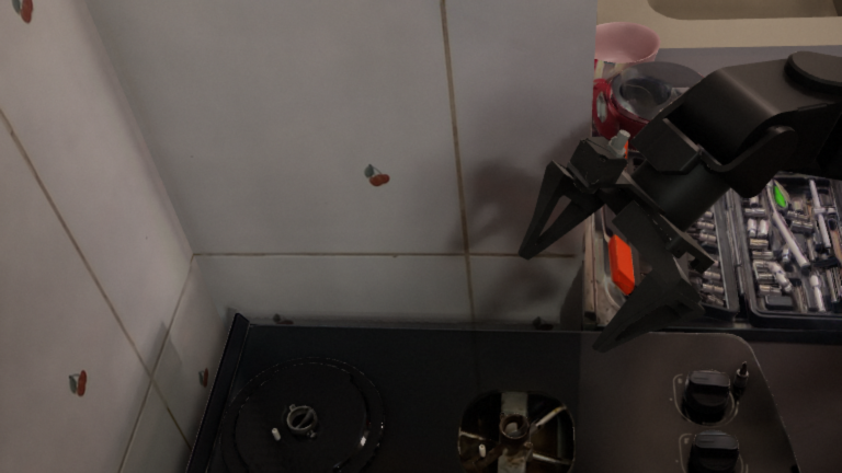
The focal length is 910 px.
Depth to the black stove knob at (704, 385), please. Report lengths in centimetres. Roughly 86.3 cm from the viewpoint.
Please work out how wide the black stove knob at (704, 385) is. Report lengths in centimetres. 4.2 cm, roughly.
